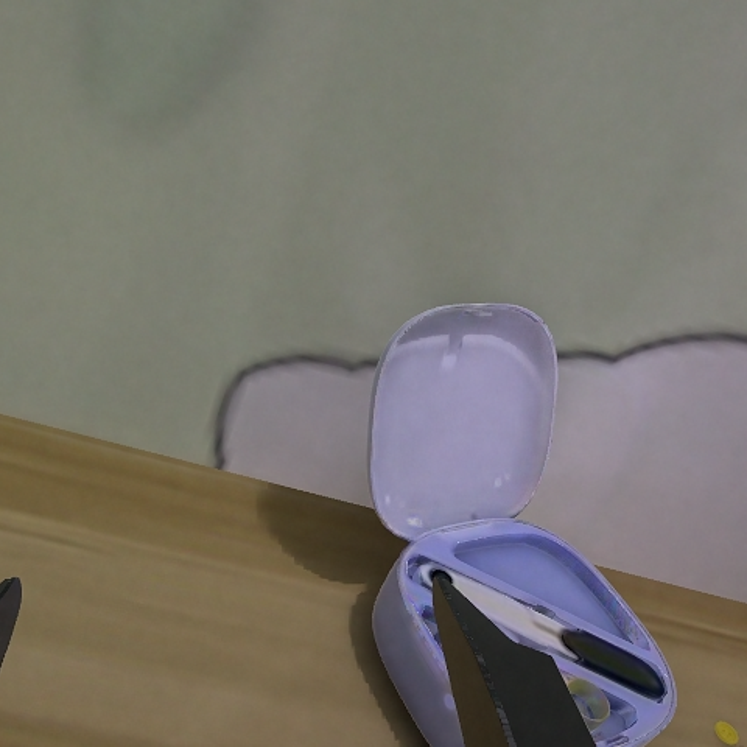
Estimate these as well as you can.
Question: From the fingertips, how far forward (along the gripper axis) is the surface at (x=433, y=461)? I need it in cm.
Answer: 21.4 centimeters

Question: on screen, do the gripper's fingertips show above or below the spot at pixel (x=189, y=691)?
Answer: Above

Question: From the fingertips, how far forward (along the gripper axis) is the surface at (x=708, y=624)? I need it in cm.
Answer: 23.1 centimeters

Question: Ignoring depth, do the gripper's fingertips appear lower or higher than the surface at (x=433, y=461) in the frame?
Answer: Lower

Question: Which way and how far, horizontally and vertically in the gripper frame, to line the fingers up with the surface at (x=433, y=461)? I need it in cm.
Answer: Right: 9.3 centimeters, down: 7.9 centimeters

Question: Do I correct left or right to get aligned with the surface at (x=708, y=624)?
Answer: Right

